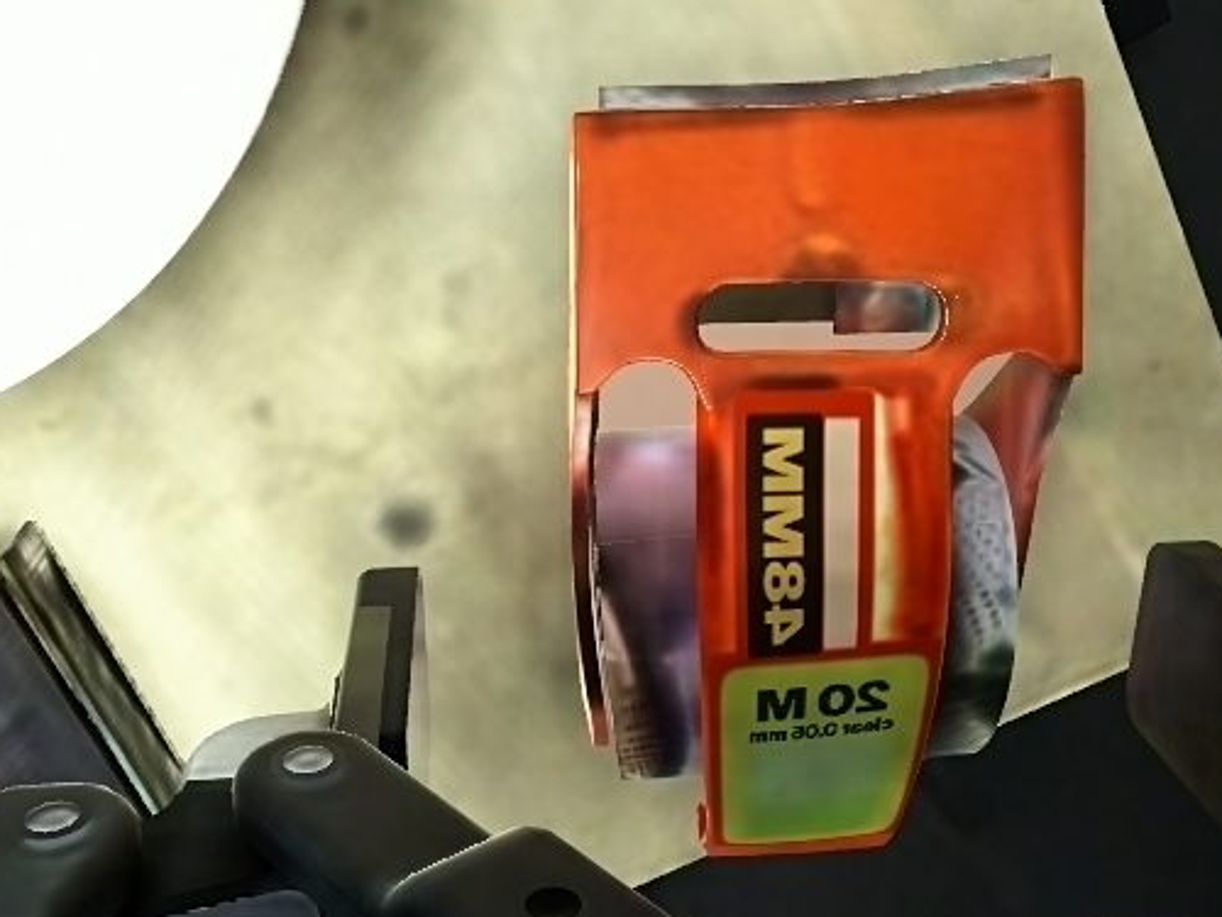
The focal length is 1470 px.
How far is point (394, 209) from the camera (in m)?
0.211
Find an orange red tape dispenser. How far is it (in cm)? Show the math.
Position in the image: (749, 480)
Edges: (570, 454), (1048, 454)
Size in the image = 1048 - 570 = 478 px
Actual size: about 5.8 cm
Distance from the camera = focal length * actual size / size in the image = 1470 * 5.8 / 478 = 17.8 cm
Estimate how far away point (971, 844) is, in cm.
138.7
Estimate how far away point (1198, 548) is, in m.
0.152
